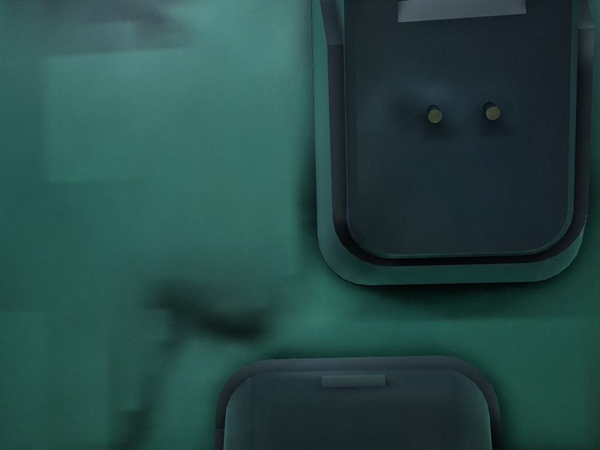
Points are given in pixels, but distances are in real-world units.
### need distance pixel (140, 355) to pixel (144, 38)
No need to be exact. Reply in plain English.
In the real scene, pixel (140, 355) and pixel (144, 38) are separated by 2 inches, point to point.

### Tell me how far into the scene pixel (144, 38) sits, measured from the camera. No need to be exact. Reply in plain English.
The photo places pixel (144, 38) at a depth of 5 inches.

### How far off is pixel (274, 396) from whoever took this picture? No need to be exact. Reply in plain English.
Pixel (274, 396) sits 4 inches from the camera.

